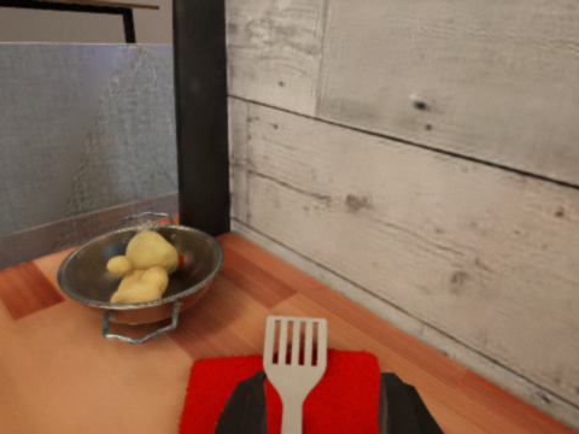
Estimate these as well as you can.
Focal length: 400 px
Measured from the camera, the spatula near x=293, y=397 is 193 mm away.
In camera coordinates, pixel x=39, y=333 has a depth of 238 mm.
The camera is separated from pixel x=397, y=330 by 249 mm.
